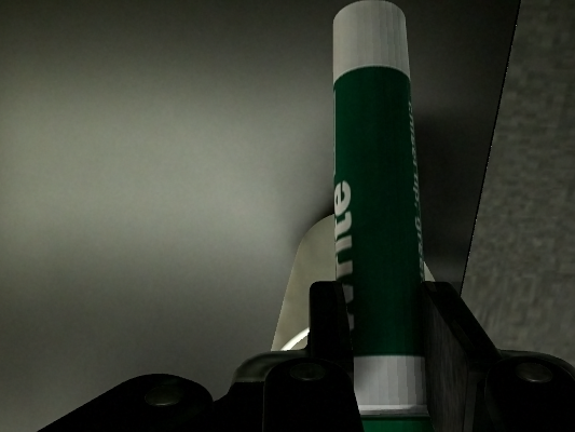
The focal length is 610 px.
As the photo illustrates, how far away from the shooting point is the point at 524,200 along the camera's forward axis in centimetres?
112.1

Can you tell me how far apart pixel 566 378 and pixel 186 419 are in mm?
50

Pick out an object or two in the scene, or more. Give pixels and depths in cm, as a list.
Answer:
- green marker (380, 279): 12.0 cm

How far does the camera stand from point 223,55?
0.948ft

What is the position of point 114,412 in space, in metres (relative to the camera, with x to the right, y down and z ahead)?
(-0.021, 0.023, 0.073)

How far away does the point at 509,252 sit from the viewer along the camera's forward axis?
1.172 m

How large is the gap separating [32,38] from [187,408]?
26.1 cm

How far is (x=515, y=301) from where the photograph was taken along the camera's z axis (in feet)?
4.020

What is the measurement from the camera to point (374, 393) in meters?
0.114

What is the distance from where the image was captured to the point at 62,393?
387 mm

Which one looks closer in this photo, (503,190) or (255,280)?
(255,280)

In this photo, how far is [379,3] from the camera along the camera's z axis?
0.141 m

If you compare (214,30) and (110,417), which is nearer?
(110,417)

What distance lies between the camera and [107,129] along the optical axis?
0.307 m

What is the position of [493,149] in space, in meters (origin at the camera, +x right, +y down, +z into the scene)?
(0.371, -0.119, 1.077)

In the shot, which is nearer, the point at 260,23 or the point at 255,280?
the point at 260,23

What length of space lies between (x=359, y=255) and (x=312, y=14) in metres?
0.186

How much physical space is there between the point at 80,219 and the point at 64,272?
0.037 meters
